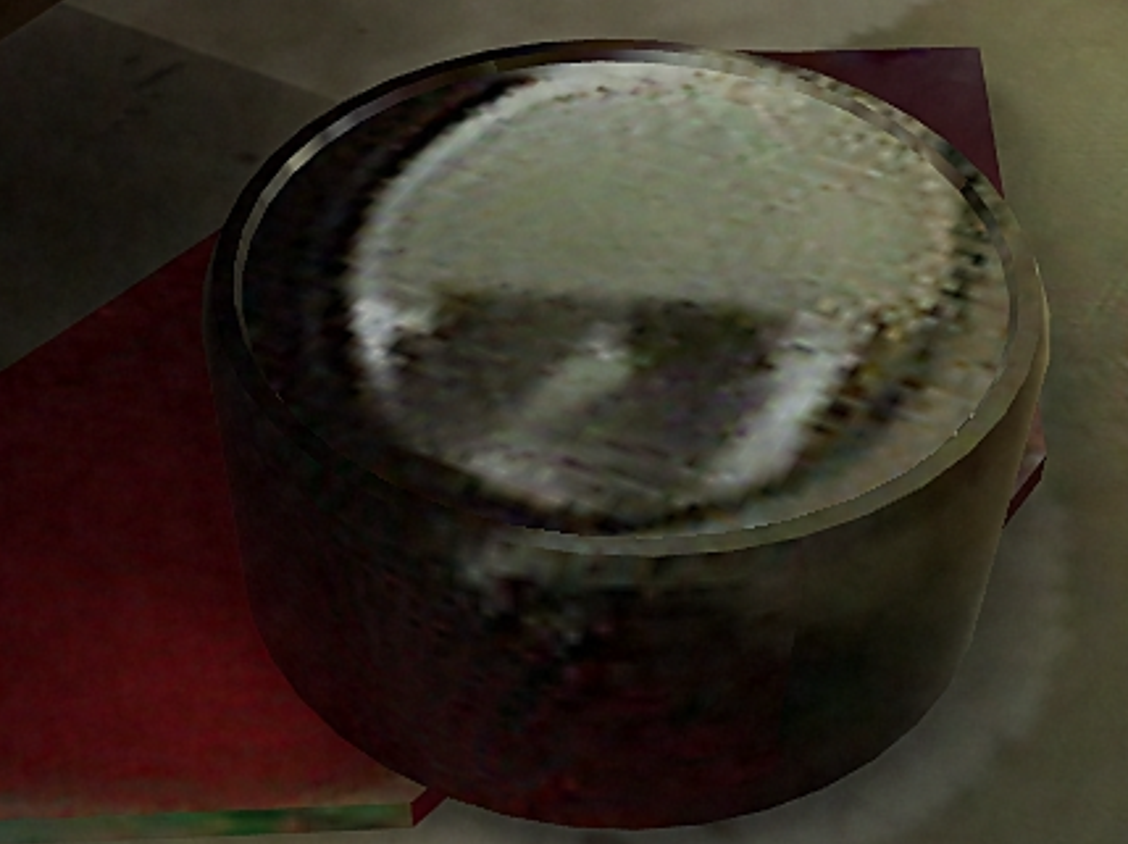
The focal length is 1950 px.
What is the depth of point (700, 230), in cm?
14.2
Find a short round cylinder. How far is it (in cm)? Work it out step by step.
Pixel: (690, 479)
Edge pixels: (218, 435), (1027, 435)
Size in pixels = 1027 − 218 = 809 px
True size ≈ 5.3 cm
Depth = focal length × true size / size in pixels = 1950 × 5.3 / 809 = 12.8 cm
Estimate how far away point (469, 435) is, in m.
0.126
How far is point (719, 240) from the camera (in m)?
0.141
